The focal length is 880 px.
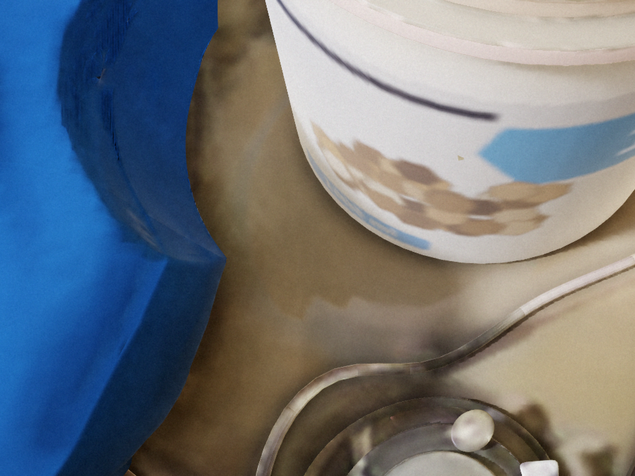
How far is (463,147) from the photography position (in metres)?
0.183

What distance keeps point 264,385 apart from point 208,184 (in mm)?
65

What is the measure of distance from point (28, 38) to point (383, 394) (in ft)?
0.427

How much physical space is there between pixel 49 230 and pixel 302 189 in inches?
4.28

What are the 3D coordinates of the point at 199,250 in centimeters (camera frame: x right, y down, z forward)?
(-2.7, 0.3, 20.1)

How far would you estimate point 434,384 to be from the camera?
24.5 centimetres

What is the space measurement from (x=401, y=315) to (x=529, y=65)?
11.7 centimetres

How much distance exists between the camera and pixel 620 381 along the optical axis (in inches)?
9.53

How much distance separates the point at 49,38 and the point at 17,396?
0.080 meters

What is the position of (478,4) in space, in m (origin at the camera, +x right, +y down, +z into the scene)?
(0.025, -0.037, 0.137)

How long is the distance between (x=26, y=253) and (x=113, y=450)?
0.042 meters

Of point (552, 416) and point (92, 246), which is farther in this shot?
point (552, 416)

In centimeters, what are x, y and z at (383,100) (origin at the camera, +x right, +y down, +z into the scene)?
(1.3, -2.8, 17.8)

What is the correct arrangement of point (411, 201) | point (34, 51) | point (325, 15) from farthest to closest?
point (411, 201), point (34, 51), point (325, 15)

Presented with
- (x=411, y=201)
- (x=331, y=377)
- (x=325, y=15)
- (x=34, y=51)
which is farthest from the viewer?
(x=331, y=377)

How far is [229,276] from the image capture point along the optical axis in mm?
260

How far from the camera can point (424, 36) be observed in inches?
5.58

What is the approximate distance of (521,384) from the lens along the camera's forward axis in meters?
0.244

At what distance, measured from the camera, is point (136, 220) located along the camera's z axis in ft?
0.608

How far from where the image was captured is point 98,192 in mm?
179

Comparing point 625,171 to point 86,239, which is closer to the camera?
point 86,239

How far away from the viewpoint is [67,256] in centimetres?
17.0

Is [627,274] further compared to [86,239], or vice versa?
[627,274]
